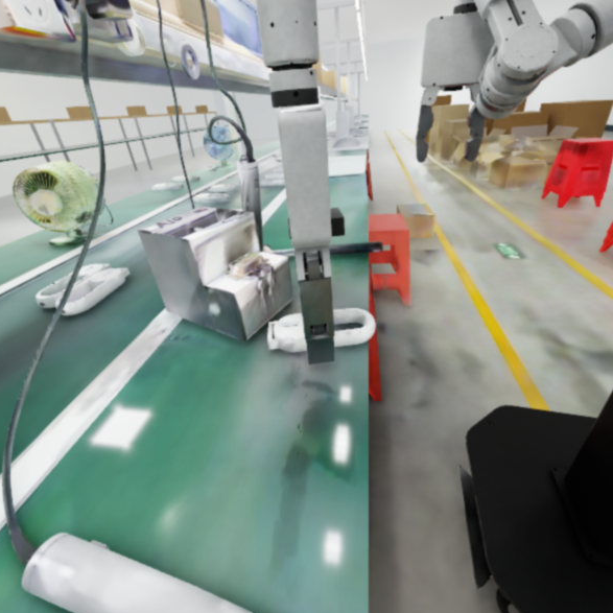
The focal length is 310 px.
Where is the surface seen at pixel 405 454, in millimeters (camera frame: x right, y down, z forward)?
(339, 482, 1095)

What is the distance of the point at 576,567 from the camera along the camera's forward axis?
0.619 meters

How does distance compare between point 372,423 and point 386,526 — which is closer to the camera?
point 386,526

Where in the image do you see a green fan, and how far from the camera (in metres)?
(57, 202), 0.818 metres

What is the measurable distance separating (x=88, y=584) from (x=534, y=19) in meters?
0.861

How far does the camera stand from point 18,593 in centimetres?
25.8

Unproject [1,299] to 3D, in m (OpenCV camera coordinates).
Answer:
(-0.636, -0.025, 0.662)

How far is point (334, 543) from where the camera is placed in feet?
0.858

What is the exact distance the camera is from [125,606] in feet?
0.724

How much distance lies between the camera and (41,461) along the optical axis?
34.4cm

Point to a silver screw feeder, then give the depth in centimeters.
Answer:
(189, 246), 41.1 centimeters

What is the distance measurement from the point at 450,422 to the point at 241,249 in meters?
1.063

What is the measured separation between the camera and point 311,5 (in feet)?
0.773

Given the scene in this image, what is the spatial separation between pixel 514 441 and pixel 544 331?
3.199ft

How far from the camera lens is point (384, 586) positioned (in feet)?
2.751

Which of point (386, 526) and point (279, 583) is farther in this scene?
point (386, 526)

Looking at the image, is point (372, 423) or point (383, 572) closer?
point (383, 572)

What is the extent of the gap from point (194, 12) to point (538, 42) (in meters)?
0.679

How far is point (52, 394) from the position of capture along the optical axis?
1.393 ft

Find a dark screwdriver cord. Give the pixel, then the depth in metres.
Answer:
[20, 543], 0.271 metres
